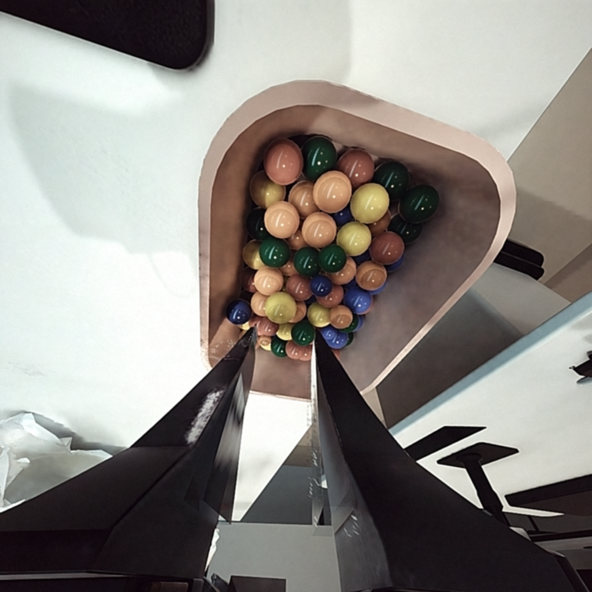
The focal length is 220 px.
> How far is the glossy ball @ (373, 276) located from the blue ball @ (244, 314)?
[A] 1.7cm
[B] 3.7cm
[C] 7.8cm
[D] 0.8cm
[C] 7.8cm
> Tell me the distance from the viewpoint to the glossy ball @ (373, 276).
[A] 25.8cm
[B] 17.5cm
[C] 38.0cm
[D] 11.9cm
[D] 11.9cm
> Which is at a greater distance from the camera, the blue ball @ (244, 314) or the green ball @ (416, 208)?
[A] the blue ball
[B] the green ball
[A] the blue ball
> For this image, is the yellow ball @ (274, 307) less than 8cm away from the camera?
[A] Yes
[B] No
[B] No
